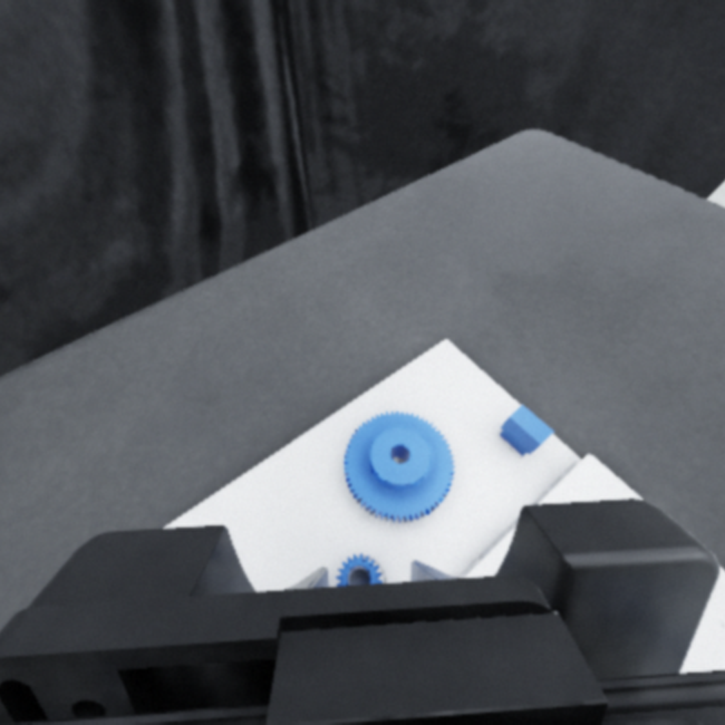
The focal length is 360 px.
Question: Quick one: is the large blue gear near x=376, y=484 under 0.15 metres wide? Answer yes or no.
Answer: yes

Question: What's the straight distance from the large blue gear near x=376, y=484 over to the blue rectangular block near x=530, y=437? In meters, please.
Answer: distance from the large blue gear near x=376, y=484 to the blue rectangular block near x=530, y=437 is roughly 0.087 metres

